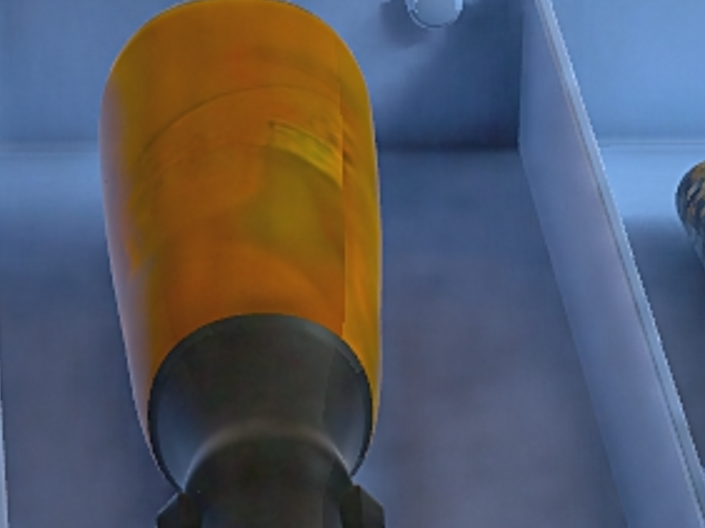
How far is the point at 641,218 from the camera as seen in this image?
56.3 centimetres

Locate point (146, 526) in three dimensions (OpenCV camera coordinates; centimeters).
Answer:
(-1.9, 2.4, 49.5)

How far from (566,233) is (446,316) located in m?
0.015

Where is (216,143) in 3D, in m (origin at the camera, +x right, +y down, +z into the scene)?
(-0.013, -0.011, 0.509)

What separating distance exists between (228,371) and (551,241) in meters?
0.078

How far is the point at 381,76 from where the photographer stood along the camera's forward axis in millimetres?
575

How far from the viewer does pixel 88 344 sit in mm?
531

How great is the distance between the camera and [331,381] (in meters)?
0.483

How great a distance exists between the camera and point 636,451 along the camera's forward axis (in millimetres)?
492

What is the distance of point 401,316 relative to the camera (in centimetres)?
53.9

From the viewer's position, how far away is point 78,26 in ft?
1.868

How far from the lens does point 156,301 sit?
0.493 metres

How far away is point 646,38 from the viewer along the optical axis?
576 mm

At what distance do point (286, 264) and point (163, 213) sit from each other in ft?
0.057

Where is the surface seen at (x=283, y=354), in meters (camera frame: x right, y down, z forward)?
(-0.006, 0.008, 0.483)

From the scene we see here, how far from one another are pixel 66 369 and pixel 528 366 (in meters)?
0.045
